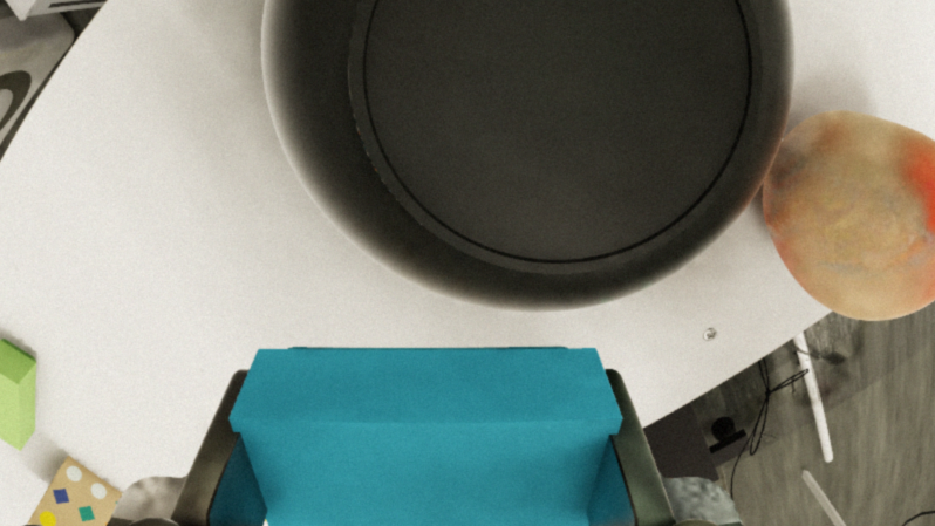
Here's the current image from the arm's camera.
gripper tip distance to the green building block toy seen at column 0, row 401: 265 millimetres
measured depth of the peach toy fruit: 121 millimetres
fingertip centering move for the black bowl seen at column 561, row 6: right by 28 millimetres, up by 74 millimetres
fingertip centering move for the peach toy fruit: right by 138 millimetres, up by 38 millimetres
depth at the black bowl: 100 millimetres
